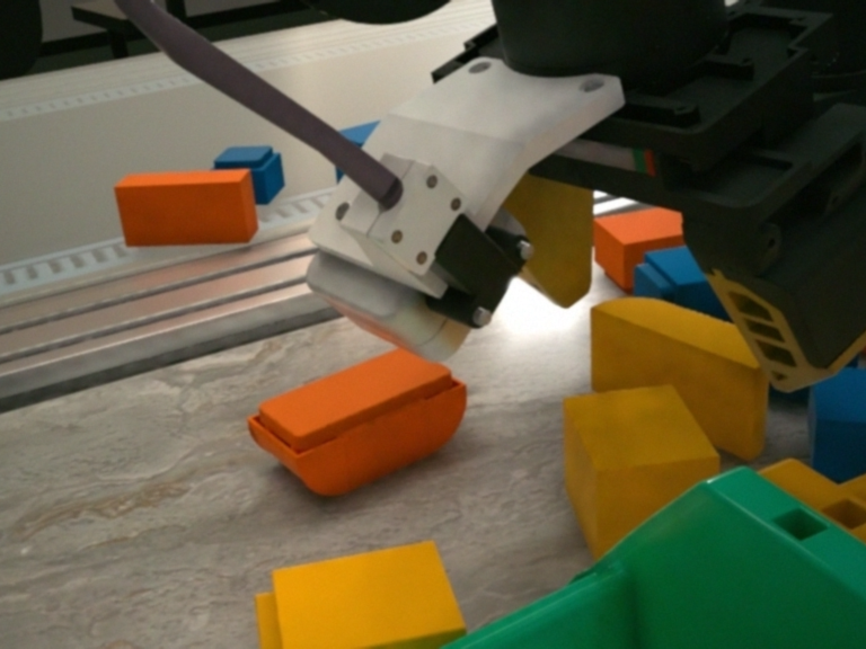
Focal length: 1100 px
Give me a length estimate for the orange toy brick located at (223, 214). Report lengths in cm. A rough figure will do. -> 7 centimeters
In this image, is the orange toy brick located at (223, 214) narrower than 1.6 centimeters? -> no
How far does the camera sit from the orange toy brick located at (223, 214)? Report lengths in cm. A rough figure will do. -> 53 centimeters
